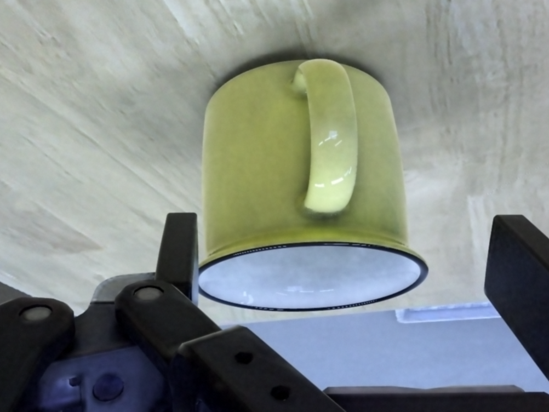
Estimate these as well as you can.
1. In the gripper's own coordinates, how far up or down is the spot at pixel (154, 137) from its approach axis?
Down by 28 millimeters.
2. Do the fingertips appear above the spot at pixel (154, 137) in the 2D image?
No.
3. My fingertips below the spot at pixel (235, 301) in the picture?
No.
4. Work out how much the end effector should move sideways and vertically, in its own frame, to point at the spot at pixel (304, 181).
Right by 2 millimeters and down by 16 millimeters.
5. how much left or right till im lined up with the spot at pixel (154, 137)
Left by 62 millimeters.
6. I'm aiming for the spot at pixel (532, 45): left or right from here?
Right.
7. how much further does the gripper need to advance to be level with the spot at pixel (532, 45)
126 millimeters.
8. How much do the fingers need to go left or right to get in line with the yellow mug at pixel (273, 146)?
Left by 9 millimeters.
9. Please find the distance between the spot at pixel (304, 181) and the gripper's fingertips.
87 millimeters.
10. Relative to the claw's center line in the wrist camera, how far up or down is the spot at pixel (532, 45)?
Up by 28 millimeters.
